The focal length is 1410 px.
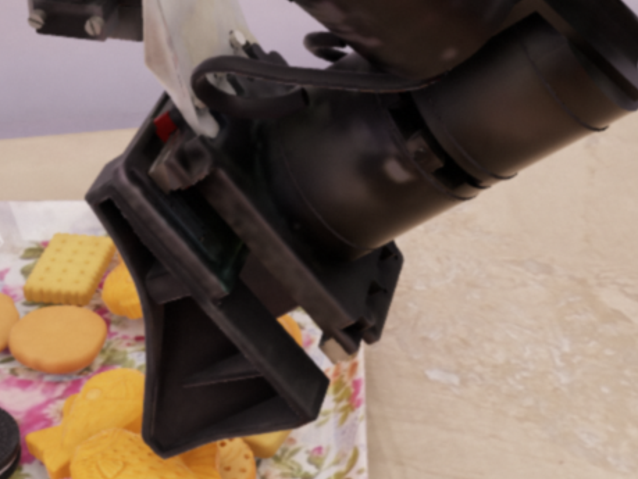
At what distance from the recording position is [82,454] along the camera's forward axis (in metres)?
0.528

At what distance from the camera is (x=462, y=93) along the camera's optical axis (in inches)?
15.40

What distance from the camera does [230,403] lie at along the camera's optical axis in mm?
470

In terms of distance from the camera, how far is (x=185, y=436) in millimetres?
485

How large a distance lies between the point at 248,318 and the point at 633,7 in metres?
0.512

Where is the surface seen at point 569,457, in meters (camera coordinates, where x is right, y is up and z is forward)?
(0.102, -0.089, 0.571)

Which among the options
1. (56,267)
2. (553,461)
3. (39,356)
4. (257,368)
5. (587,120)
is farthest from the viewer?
(56,267)

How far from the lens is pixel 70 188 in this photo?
751mm

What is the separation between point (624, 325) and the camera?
644mm

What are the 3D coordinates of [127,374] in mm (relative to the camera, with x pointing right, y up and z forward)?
(-79, -56, 582)

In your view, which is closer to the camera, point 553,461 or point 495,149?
point 495,149

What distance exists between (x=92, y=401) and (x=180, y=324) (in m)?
0.128

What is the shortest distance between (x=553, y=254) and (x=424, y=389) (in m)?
0.124

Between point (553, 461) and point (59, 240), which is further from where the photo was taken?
point (59, 240)

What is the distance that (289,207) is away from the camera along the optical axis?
0.425 metres

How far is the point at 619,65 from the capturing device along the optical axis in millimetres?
391
